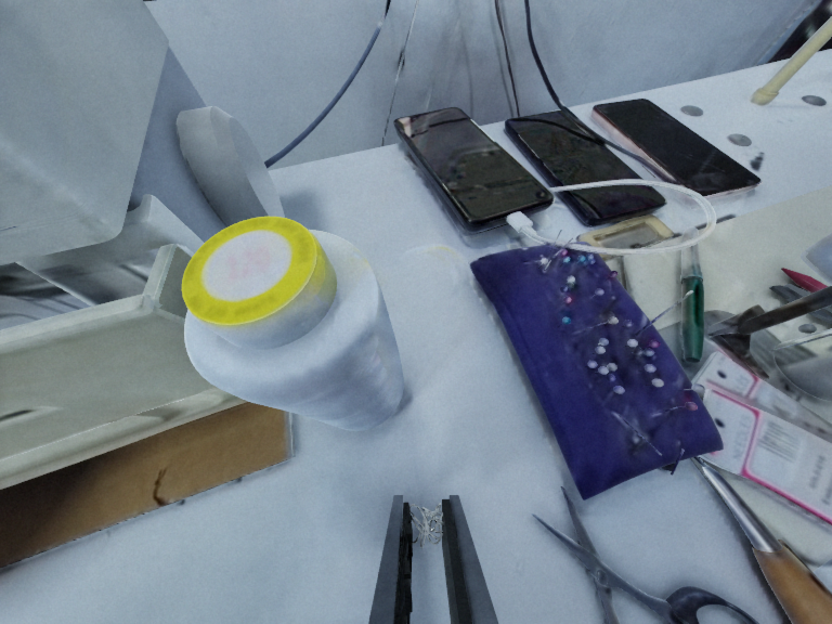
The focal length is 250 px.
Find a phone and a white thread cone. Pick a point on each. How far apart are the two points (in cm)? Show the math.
Phone: at (689, 164), depth ~ 23.3 cm
White thread cone: at (276, 311), depth ~ 4.3 cm
Offset in the image plane ~ 31.2 cm
Depth offset = 23.3 - 4.3 = 19.0 cm
Total distance = sqrt(offset in the image plane**2 + depth offset**2) = sqrt(31.2**2 + 19.0**2) = 36.5 cm
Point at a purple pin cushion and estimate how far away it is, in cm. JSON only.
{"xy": [590, 328], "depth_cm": 12.7}
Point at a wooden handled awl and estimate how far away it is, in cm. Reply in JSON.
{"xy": [783, 577], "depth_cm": 10.1}
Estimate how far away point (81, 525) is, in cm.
11.6
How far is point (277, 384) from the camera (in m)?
0.05
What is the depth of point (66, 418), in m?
0.08
